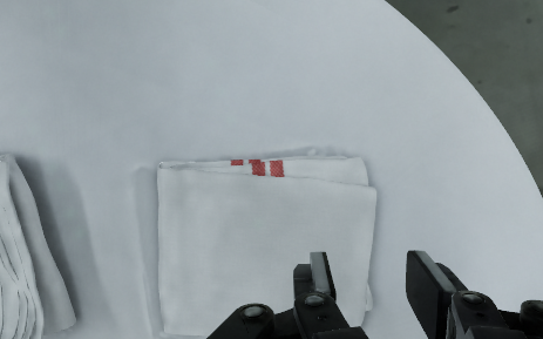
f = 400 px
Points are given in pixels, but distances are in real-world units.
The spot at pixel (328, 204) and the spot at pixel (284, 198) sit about 4 centimetres from each other.
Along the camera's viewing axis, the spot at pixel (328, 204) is 31 centimetres out.
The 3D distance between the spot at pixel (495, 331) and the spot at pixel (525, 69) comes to 112 centimetres.
